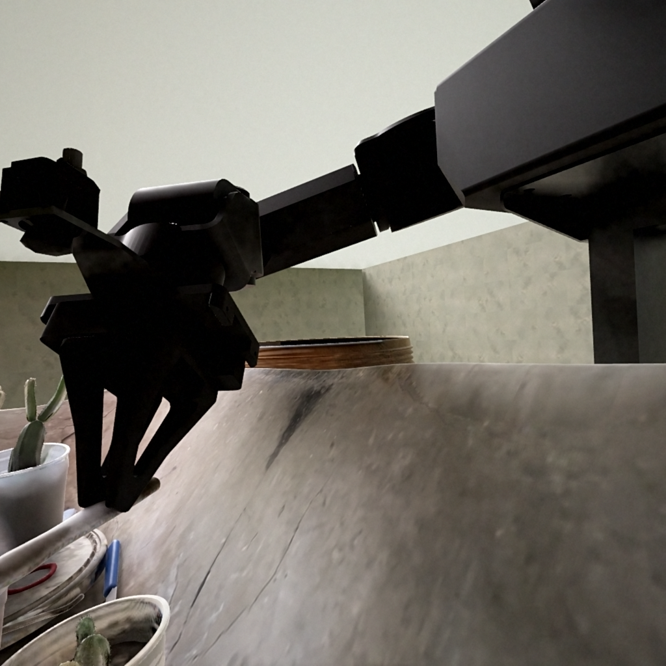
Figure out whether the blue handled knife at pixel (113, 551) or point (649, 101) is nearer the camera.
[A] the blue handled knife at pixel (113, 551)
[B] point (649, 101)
B
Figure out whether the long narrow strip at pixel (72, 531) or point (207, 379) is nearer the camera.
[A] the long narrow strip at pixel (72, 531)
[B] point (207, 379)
A
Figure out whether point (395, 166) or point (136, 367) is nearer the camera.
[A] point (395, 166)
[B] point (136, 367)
B
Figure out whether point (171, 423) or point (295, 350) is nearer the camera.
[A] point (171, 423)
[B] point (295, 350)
A
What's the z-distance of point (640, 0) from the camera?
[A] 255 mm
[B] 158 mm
A
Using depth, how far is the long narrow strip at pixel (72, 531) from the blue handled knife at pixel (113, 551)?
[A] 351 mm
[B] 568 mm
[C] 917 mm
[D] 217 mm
A
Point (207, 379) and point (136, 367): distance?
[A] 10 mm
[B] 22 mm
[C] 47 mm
C
